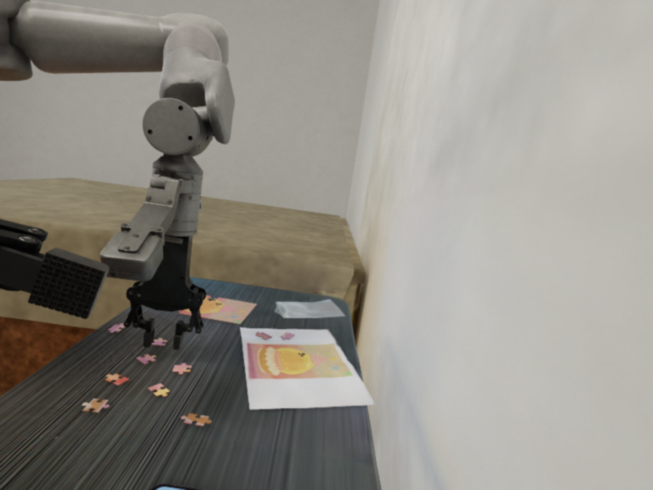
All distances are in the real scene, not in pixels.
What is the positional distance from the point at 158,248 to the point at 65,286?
0.24 meters

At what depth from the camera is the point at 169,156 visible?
0.43 m

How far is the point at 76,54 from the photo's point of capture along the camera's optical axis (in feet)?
1.98

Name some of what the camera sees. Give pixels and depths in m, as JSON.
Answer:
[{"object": "white reference picture sheet", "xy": [288, 380], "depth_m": 0.497}, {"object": "clear plastic bag", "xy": [315, 310], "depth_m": 0.744}, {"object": "partly assembled puzzle", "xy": [210, 308], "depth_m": 0.691}]

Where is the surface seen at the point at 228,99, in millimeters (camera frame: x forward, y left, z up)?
(478, 121, 179)

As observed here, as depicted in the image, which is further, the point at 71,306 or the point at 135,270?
the point at 135,270

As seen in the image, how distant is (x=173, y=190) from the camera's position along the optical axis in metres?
0.41

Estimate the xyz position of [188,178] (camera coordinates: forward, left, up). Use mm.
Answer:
(443, 158, 77)

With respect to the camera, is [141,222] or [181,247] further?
[181,247]

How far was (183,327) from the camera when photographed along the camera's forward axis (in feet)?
1.62

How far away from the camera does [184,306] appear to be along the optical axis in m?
0.48

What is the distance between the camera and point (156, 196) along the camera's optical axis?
40.7 centimetres

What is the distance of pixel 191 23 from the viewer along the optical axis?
2.052 ft

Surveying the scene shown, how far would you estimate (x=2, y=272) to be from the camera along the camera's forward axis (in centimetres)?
12.2

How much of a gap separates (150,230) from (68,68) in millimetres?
445

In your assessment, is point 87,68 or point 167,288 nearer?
point 167,288

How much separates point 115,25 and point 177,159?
13.73 inches

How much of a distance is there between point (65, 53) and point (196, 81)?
29.3cm
